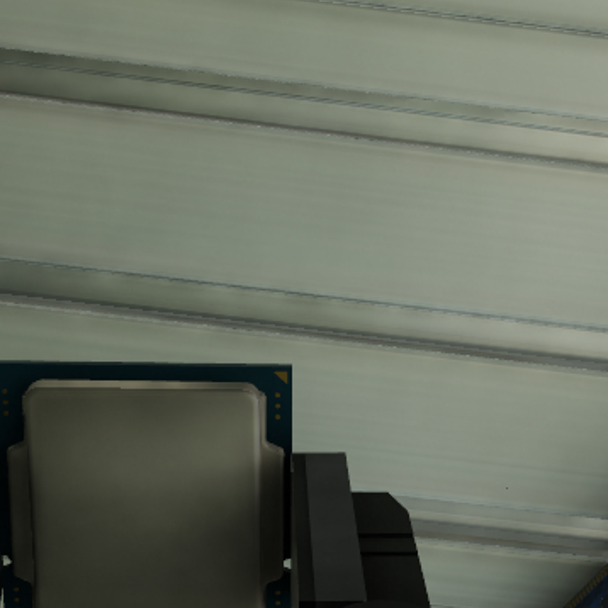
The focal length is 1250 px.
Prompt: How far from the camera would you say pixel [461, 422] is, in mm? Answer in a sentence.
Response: That's 249 millimeters.

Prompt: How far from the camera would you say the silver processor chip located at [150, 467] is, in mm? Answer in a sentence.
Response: That's 155 millimeters.

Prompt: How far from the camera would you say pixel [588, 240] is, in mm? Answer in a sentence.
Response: That's 238 millimeters.

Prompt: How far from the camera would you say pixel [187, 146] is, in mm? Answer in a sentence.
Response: That's 230 millimeters.

